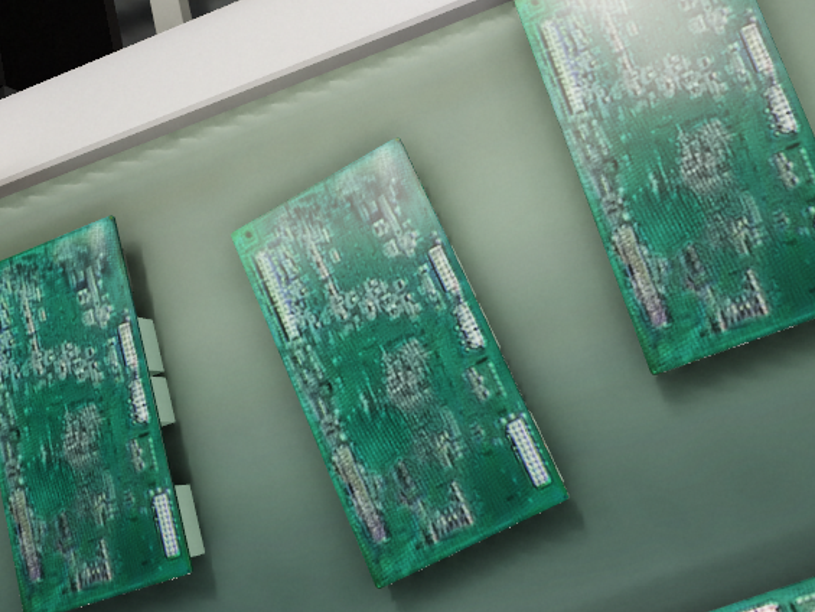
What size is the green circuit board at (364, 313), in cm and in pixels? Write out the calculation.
Real span: about 16.4 cm
Opposite edges: (306, 189), (474, 543)
Apparent span = sqrt((474 - 306)^2 + (543 - 189)^2) = 392 px
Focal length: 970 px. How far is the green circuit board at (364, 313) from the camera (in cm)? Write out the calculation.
Depth = focal length * real span / apparent span = 970 * 16.4 / 392 = 40.6 cm
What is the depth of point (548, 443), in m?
0.39
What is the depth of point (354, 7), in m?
0.42
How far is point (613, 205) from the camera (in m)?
0.38
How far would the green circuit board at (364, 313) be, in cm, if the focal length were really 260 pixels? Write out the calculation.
Depth = focal length * real span / apparent span = 260 * 16.4 / 392 = 10.9 cm
